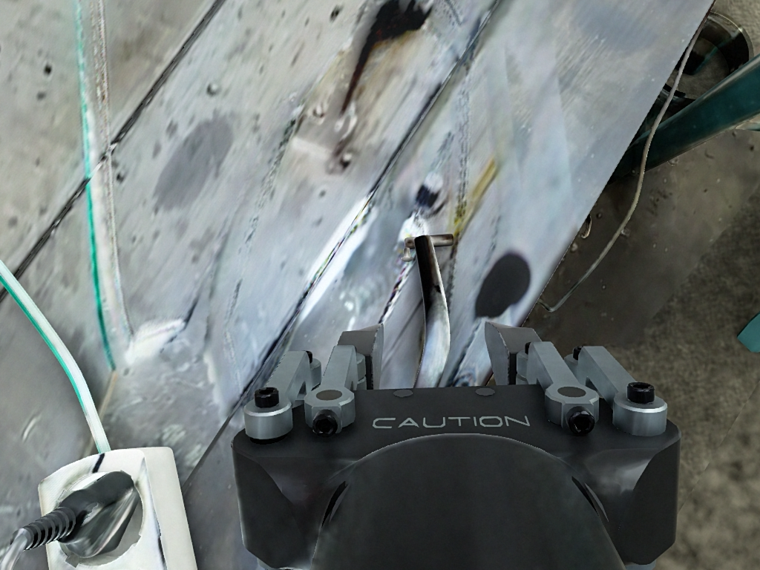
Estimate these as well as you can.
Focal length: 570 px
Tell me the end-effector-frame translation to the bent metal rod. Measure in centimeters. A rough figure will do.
Shift 0 cm left, 1 cm up and 3 cm forward.

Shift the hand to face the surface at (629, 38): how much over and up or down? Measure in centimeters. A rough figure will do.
Move the gripper 10 cm right and 13 cm up.

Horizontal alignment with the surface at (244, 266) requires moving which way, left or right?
The answer is left.

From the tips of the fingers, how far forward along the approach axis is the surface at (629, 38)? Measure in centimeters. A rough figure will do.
Around 10 cm to go.

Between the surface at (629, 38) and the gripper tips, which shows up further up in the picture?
In the picture, the surface at (629, 38) appears further up.

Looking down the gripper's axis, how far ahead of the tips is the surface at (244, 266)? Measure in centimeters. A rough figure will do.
Roughly 5 cm ahead of the tips.

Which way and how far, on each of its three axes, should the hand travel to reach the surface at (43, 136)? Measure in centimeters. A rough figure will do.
Estimate: 21 cm left, 8 cm up and 9 cm forward.

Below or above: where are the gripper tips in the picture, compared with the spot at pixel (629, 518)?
In the picture, the gripper tips are above the spot at pixel (629, 518).

